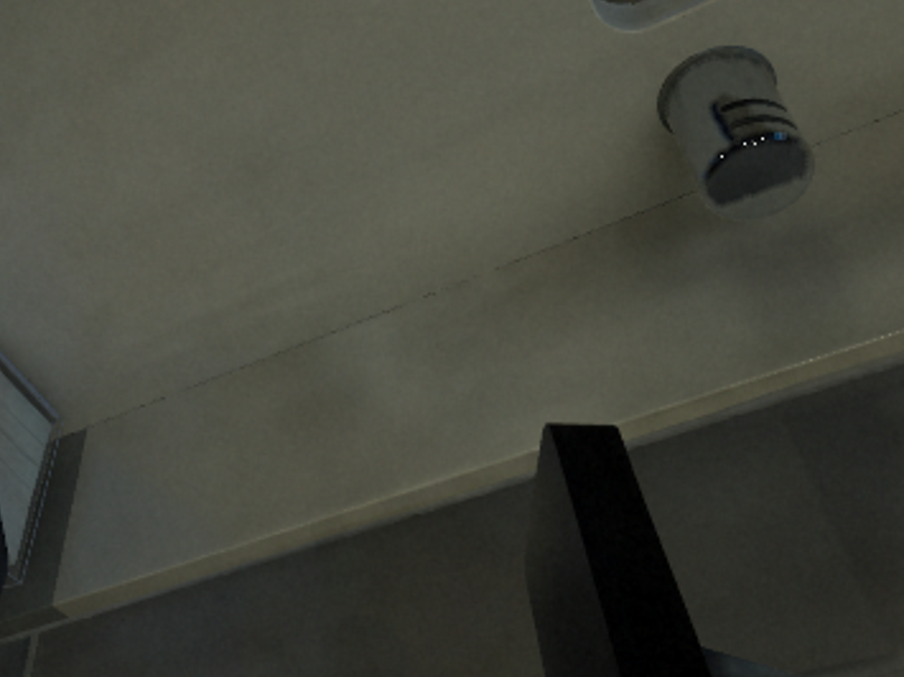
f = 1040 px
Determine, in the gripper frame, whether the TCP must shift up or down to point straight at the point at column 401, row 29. Down
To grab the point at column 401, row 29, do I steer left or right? Right
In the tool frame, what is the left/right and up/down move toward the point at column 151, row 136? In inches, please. Left by 2.4 in, down by 4.2 in
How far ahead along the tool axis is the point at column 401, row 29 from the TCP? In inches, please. Approx. 11.6 in
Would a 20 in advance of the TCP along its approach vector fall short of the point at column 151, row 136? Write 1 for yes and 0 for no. 0
